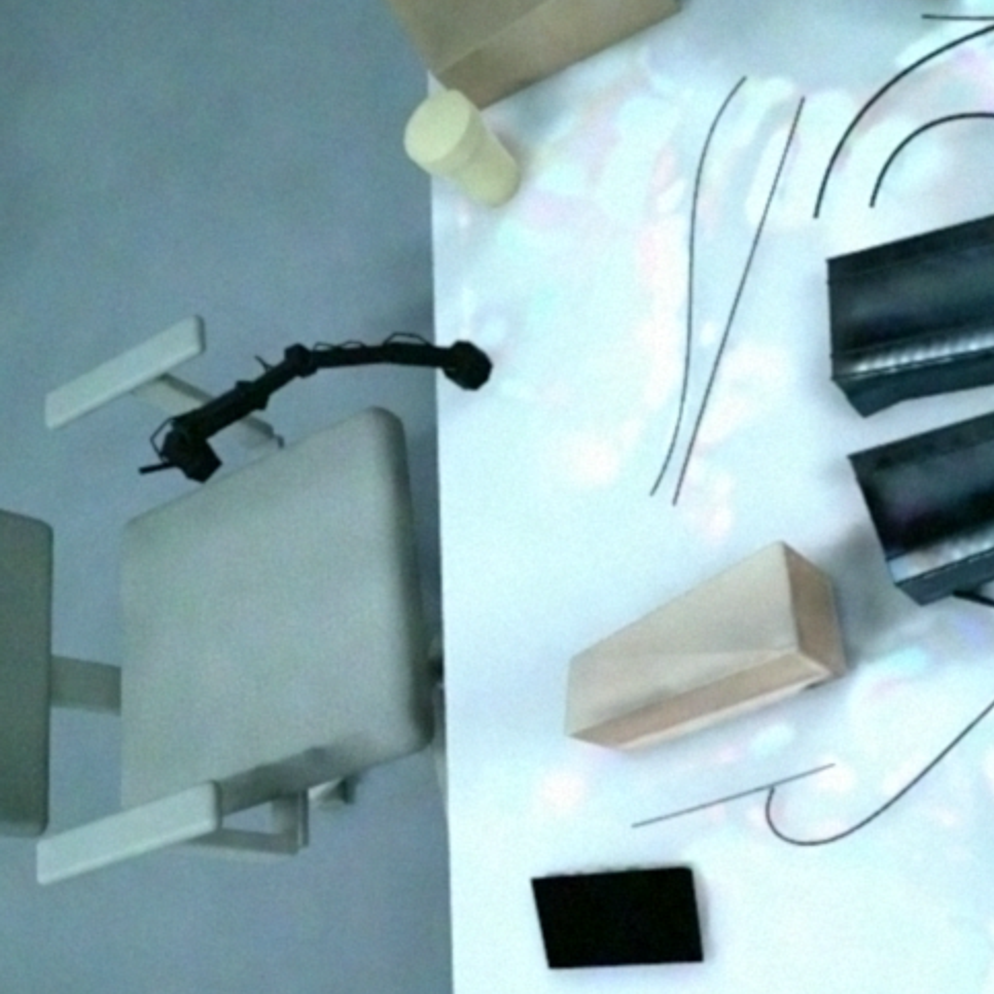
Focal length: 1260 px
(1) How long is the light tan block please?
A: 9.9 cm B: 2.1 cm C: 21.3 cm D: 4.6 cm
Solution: C
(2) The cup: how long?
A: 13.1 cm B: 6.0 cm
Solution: A
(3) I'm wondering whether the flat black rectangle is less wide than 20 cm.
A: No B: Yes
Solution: B
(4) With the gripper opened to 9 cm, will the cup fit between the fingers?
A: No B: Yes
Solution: B
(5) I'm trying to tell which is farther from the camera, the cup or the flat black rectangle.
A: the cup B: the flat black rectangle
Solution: A
